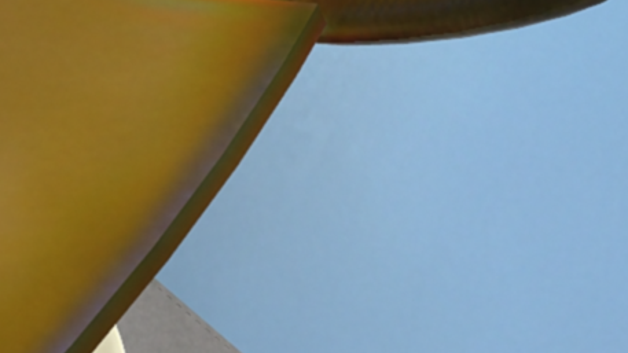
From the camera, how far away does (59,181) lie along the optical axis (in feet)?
0.581

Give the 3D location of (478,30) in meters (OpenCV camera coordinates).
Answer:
(0.021, -0.018, 0.183)

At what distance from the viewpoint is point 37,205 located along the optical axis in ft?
0.574

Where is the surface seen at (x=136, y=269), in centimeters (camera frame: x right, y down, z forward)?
(-2.0, 1.1, 16.3)

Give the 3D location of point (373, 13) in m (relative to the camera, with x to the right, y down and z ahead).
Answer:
(0.008, -0.021, 0.185)

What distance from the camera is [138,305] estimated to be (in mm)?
826

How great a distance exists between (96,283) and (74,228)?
11 millimetres

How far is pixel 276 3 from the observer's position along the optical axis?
19.1cm

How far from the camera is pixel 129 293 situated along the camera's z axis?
6.36 inches

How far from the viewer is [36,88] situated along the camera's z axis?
19.2cm

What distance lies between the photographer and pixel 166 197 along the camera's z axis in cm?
17.1

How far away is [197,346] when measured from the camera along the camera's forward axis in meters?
0.841

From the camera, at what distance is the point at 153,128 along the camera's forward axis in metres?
0.180
